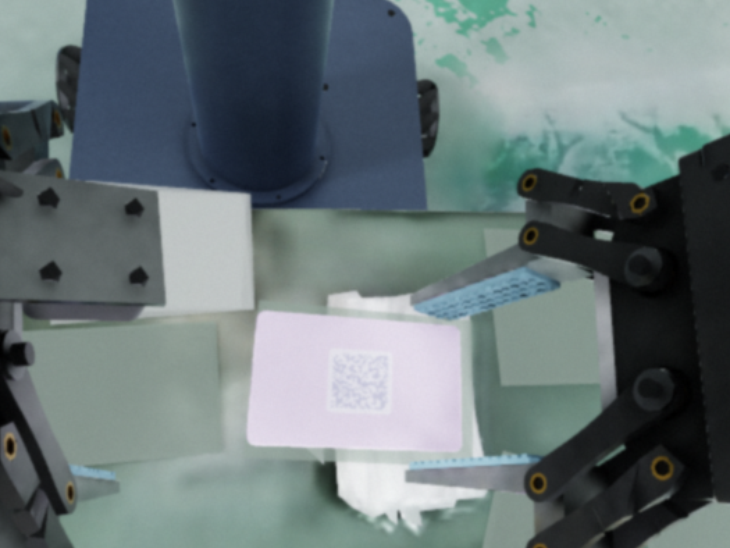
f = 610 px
Let me check the distance from the purple card located at (334, 384) to the spot at (559, 141). (Unit: cm) Just the number. -> 122.7
At what distance from the camera does the purple card located at (334, 384) appear (cm)? Just the number. -> 24.1
Relative to the camera, is the spot at (559, 141) nearer than the spot at (584, 189)? Yes or no? -> no
Tell me if the spot at (526, 63) is nearer to the camera than 70 centimeters. Yes or no? -> no
